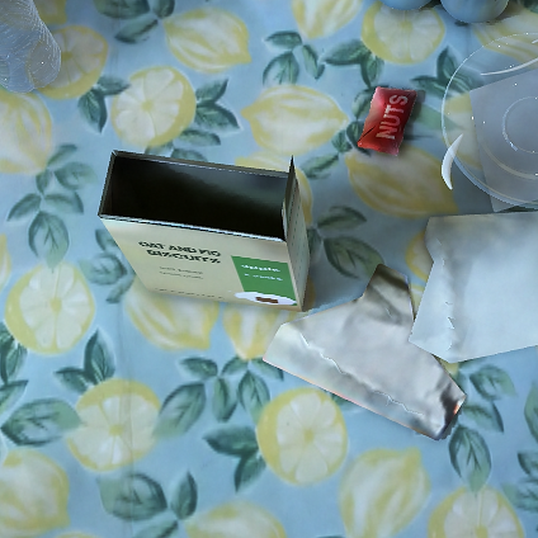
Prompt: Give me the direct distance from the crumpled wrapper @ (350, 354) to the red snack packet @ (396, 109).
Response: roughly 225 millimetres

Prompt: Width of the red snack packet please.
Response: My estimate is 33 millimetres.

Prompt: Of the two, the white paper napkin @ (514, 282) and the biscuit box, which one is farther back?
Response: The white paper napkin is more distant.

